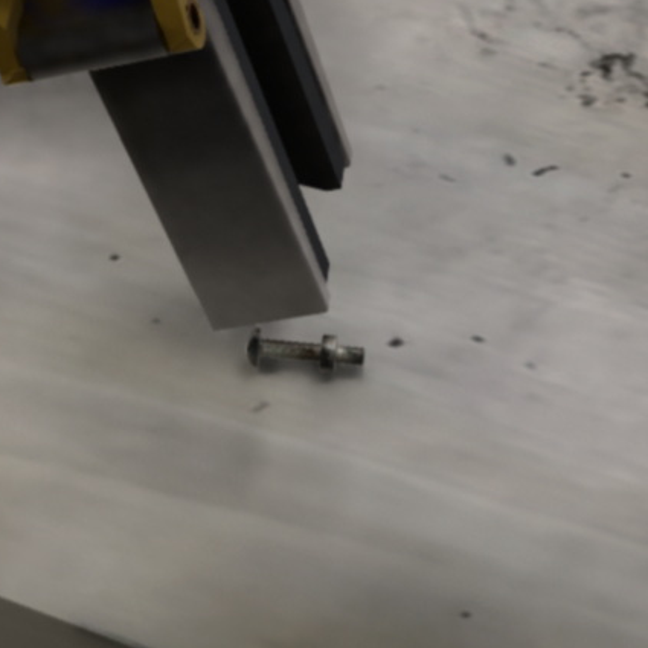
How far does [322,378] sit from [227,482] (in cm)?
3.2

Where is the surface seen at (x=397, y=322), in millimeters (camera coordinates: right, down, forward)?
(14, 0, 504)

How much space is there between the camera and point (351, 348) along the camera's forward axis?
491mm

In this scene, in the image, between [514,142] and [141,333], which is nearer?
[141,333]

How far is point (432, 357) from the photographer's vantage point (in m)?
0.50

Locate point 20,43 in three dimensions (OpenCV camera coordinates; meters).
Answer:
(-0.046, -0.042, 0.395)

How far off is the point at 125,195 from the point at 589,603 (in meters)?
0.14

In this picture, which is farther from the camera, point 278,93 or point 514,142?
point 514,142

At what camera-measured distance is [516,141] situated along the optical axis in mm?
546

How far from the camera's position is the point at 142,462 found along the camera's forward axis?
1.558ft

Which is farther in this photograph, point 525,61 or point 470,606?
point 525,61

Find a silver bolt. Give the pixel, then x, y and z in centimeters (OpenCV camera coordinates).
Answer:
(290, 348), at (-0.6, 0.5, 49.0)

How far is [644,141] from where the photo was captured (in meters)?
0.55

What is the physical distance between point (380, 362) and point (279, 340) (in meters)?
0.02

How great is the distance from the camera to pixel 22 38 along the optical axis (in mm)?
395

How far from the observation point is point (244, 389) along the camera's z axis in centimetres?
48.9

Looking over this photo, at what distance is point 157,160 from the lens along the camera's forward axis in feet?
1.42

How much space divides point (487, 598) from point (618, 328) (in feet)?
0.25
